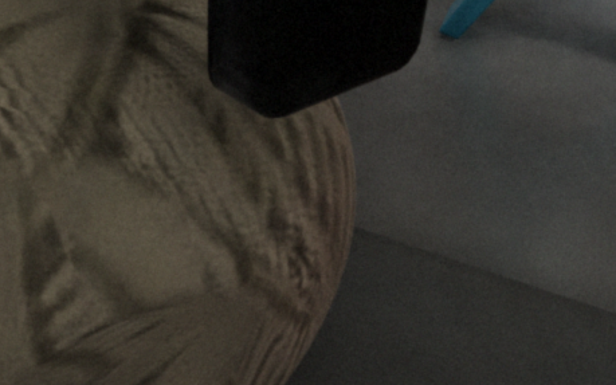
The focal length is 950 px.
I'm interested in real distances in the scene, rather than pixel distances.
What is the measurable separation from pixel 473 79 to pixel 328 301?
0.165 m

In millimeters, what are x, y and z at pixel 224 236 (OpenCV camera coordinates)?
(-9, 5, 107)

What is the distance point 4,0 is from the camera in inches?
4.39

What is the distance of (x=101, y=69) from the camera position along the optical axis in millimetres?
106

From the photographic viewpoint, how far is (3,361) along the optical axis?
0.099m

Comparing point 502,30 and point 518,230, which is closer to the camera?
point 518,230

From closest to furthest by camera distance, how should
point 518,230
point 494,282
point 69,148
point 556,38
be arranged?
1. point 69,148
2. point 494,282
3. point 518,230
4. point 556,38

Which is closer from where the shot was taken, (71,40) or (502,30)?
(71,40)

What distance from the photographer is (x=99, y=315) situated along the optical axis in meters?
0.100

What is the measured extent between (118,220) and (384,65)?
3.3 cm

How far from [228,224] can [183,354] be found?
1.7cm

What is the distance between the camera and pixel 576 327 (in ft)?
0.590

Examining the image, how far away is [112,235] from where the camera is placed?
0.329ft

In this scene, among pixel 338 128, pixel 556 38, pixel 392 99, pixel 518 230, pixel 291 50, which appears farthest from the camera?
pixel 556 38

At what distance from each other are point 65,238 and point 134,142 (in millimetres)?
13

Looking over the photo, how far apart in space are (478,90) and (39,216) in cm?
19.7

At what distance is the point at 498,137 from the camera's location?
0.253m

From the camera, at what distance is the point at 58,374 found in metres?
0.103

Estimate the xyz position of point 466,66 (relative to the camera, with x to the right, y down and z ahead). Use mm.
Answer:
(48, -38, 289)

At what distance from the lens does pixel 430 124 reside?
256 mm

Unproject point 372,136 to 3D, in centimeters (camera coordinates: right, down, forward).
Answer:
(1.7, -1.5, 24.7)

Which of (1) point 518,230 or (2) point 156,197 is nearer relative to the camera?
(2) point 156,197

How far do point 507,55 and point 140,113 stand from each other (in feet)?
0.701
